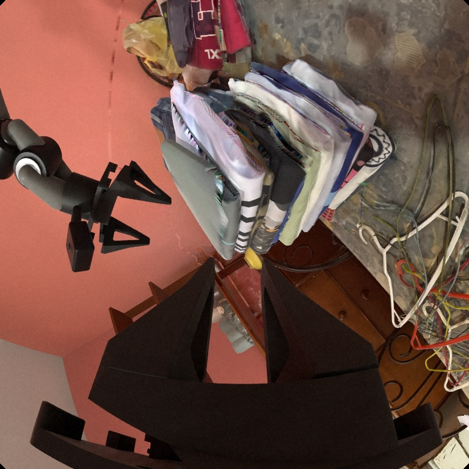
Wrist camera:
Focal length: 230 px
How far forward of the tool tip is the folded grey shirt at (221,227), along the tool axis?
~134 millimetres
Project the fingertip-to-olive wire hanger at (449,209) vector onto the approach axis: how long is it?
~83 millimetres
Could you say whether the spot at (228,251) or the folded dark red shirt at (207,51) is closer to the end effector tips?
the spot at (228,251)
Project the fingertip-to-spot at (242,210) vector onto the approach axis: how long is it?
~121 millimetres
